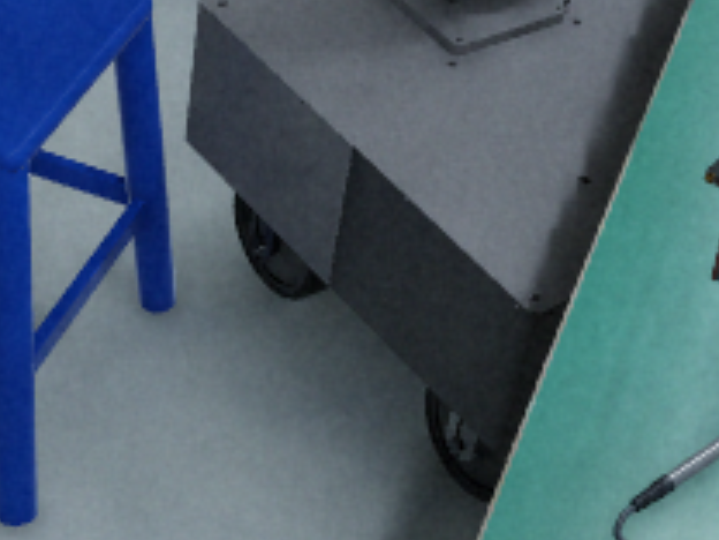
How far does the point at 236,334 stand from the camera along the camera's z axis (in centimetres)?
222.2

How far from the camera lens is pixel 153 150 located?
2047mm

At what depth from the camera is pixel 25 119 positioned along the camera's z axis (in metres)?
1.743

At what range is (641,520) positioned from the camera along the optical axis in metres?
1.090

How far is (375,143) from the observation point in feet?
6.145

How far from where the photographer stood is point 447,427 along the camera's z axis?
200.2 cm

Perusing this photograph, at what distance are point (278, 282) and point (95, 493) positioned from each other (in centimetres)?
36.1

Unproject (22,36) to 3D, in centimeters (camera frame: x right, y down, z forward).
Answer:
(-32.1, -22.5, 183.6)

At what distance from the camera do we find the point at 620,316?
1223 mm

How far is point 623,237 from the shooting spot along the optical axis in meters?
1.286

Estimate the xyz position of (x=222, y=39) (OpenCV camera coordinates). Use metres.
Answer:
(-0.143, -0.245, 1.997)

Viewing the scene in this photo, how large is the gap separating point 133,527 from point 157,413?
16.7 cm

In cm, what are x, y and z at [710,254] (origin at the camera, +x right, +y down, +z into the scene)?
(24.9, -1.1, 128.6)

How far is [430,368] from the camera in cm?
188.6
